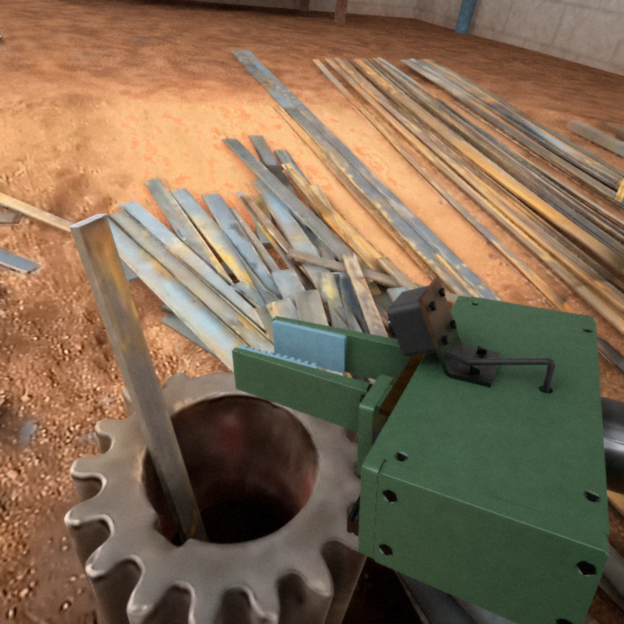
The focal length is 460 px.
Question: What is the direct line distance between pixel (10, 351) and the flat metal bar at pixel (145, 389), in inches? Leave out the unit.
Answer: 14.1

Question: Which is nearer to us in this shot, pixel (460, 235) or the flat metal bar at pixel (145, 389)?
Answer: flat metal bar at pixel (145, 389)

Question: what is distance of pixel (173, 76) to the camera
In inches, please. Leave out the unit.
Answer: 51.5

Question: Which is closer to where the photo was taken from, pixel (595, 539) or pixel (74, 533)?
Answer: pixel (595, 539)

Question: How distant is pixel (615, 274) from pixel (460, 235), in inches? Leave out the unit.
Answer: 10.1

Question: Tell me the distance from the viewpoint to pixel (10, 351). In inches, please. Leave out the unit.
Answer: 21.4

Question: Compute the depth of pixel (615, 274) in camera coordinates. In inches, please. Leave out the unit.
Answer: 30.4

